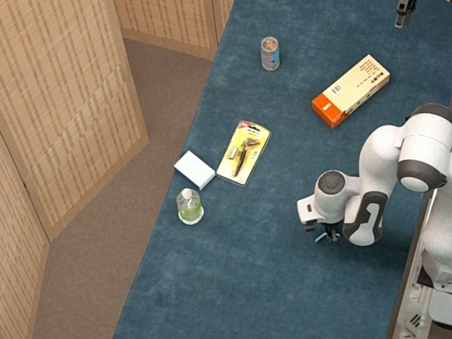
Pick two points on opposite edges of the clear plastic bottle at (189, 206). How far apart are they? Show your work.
Physical size ≈ 6.5 cm
Endpoints: (178, 210), (200, 203)
Size in pixels = √((200 - 178)² + (210 - 203)²) = 23 px
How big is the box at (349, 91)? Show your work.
Physical size ≈ 23.5 cm
Endpoints: (320, 116), (381, 65)
Size in pixels = √((381 - 320)² + (116 - 65)²) = 80 px
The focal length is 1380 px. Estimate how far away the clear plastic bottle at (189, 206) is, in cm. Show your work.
Depth = focal length × physical size / size in pixels = 1380 × 6.5 / 23 = 390.0 cm
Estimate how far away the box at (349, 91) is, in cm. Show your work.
Depth = focal length × physical size / size in pixels = 1380 × 23.5 / 80 = 405.4 cm
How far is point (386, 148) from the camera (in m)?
3.260
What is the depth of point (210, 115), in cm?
406.3
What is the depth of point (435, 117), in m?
3.223
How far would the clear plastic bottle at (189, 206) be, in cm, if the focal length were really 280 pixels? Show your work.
Depth = focal length × physical size / size in pixels = 280 × 6.5 / 23 = 79.1 cm
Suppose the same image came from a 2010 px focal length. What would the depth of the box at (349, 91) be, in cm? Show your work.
Depth = focal length × physical size / size in pixels = 2010 × 23.5 / 80 = 590.4 cm
